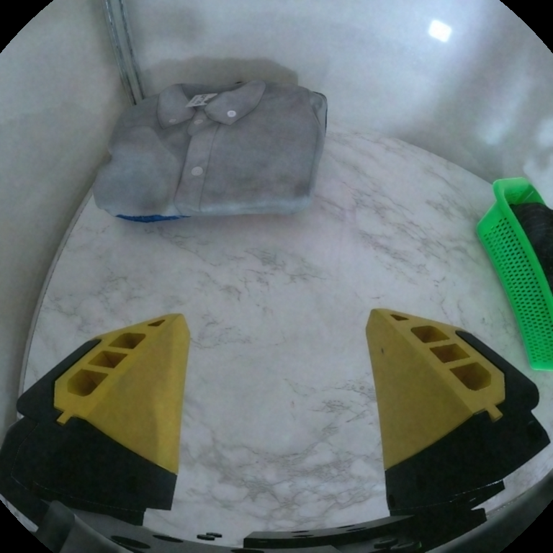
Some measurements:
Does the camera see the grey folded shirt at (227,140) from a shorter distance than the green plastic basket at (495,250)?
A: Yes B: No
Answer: A
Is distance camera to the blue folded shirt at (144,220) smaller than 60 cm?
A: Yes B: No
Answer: A
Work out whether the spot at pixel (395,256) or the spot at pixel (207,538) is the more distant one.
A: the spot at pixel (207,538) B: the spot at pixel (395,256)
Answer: B
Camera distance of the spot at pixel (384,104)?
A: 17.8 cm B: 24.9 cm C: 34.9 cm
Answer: C
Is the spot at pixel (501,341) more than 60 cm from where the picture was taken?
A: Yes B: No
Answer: B
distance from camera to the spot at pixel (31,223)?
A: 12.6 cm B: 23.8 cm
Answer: B
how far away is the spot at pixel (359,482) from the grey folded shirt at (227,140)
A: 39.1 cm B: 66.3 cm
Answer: A
